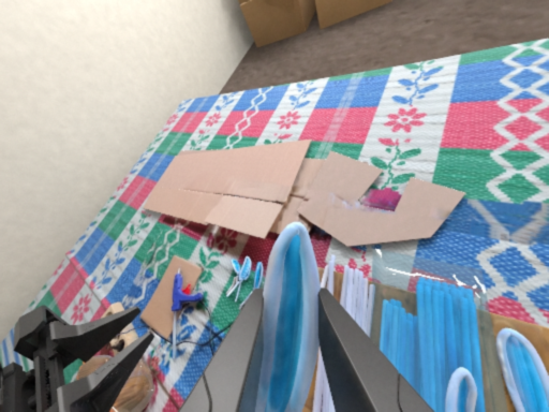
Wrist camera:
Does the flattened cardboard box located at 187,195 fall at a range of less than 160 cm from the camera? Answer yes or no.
yes
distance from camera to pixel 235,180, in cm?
79.4 cm
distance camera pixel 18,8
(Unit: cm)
84.7 cm
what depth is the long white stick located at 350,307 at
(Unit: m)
0.230 m
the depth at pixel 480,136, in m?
0.518 m
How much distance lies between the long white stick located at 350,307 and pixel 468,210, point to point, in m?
0.433 m
